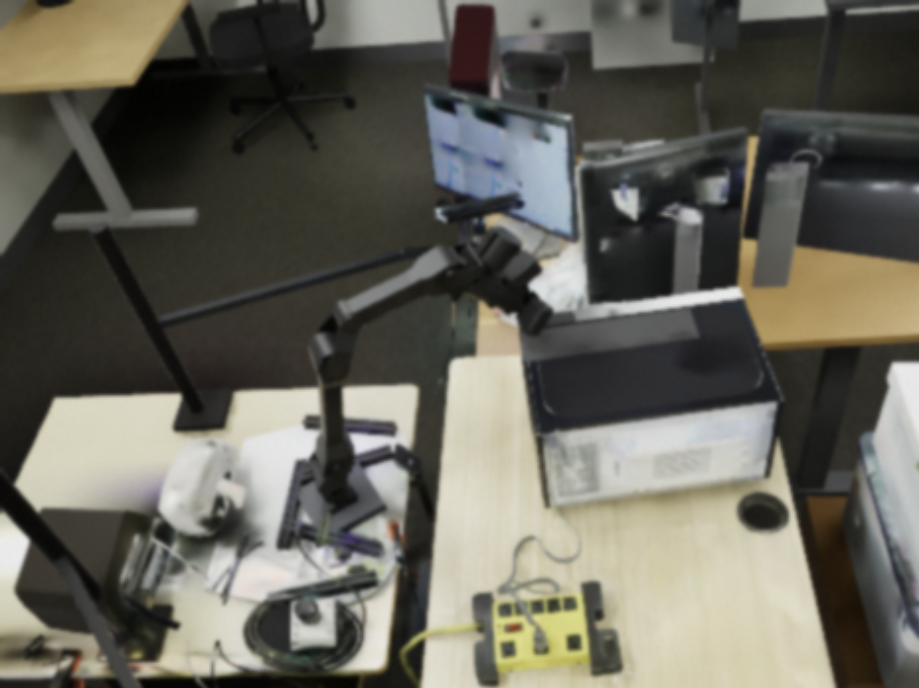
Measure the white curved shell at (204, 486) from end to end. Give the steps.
Real size ≈ 19.5 cm
Edge pixels: (192, 535), (216, 438)
Size in the image = √((216 - 192)² + (535 - 438)²) = 100 px
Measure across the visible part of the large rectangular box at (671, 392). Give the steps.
Real size ≈ 44.0 cm
Edge pixels: (529, 413), (776, 378)
Size in the image = √((776 - 529)² + (413 - 378)²) = 249 px
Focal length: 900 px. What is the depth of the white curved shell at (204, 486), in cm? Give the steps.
Distance = focal length · real size / size in the image = 900 · 19.5 / 100 = 175.5 cm
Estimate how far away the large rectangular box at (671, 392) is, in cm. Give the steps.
Distance = focal length · real size / size in the image = 900 · 44.0 / 249 = 159.0 cm
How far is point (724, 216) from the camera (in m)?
2.025
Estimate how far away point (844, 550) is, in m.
2.010
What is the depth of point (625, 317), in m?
1.732
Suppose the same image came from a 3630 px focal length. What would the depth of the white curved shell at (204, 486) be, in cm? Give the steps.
Distance = focal length · real size / size in the image = 3630 · 19.5 / 100 = 707.9 cm
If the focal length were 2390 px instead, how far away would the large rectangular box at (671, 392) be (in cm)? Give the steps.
Distance = focal length · real size / size in the image = 2390 · 44.0 / 249 = 422.3 cm
